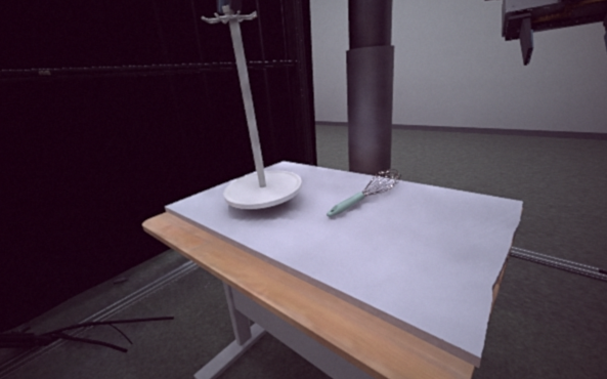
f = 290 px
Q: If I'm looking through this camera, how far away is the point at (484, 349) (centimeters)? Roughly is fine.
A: About 103 cm.
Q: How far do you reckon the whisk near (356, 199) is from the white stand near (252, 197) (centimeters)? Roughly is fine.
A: About 26 cm.
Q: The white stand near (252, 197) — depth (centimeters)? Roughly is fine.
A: About 72 cm.
